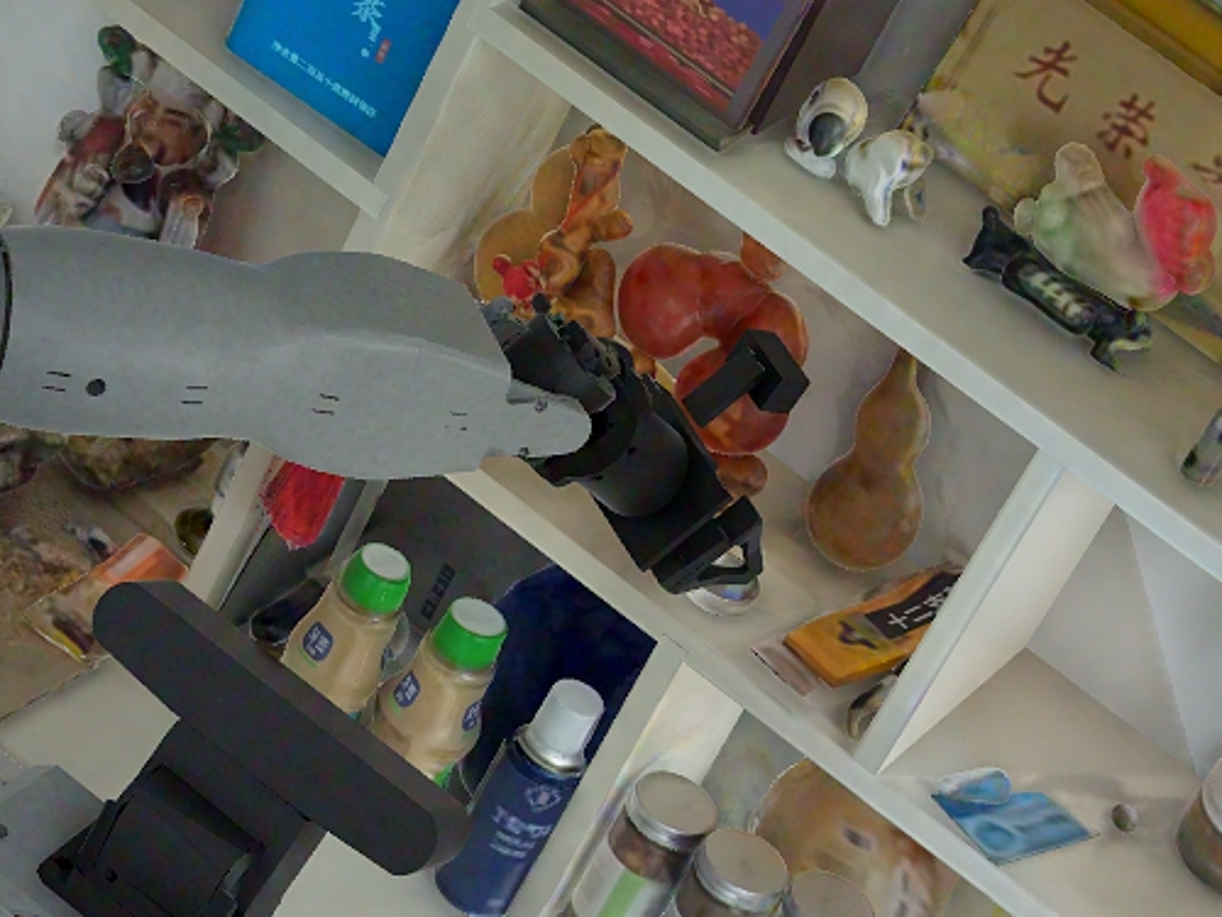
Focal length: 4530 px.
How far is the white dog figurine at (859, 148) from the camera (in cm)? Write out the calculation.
Real size ~ 8.7 cm
Edges: (803, 105), (926, 201)
Size in the image = sqrt((926 - 803)**2 + (201 - 105)**2) = 156 px
Distance from the camera = focal length * real size / size in the image = 4530 * 8.7 / 156 = 252.6 cm
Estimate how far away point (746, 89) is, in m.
2.497
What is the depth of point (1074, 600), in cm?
268.6
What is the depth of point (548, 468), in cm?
248.1
